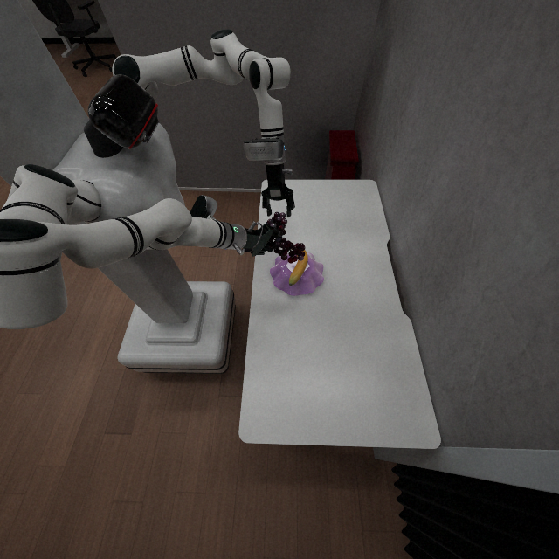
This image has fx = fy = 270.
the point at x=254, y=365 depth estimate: 0.90 metres
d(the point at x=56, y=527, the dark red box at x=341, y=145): 2.56 metres
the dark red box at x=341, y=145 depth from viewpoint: 1.74 metres
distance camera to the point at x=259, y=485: 1.32 metres
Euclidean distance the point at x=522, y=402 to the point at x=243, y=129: 2.13 metres
